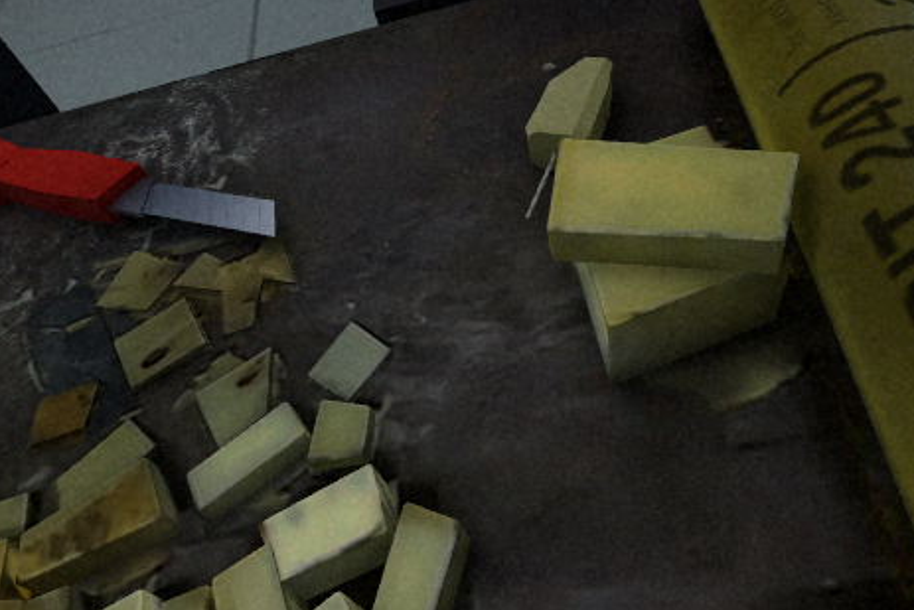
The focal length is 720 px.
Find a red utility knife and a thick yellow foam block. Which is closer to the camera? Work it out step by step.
Red utility knife: pixel (40, 180), depth ≈ 34.7 cm
Thick yellow foam block: pixel (699, 308), depth ≈ 21.2 cm
Comparison: 21.2 < 34.7
Closer: thick yellow foam block
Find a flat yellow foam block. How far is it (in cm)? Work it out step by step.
Pixel: (747, 216)
Edges: (550, 198), (791, 214)
Size in the image = √((791 − 550)² + (214 − 198)²) = 242 px
Physical size ≈ 6.6 cm
Depth = focal length × physical size / size in the image = 720 × 6.6 / 242 = 19.6 cm
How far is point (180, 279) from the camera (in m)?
0.31
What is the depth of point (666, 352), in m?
0.23
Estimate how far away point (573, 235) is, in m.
0.21
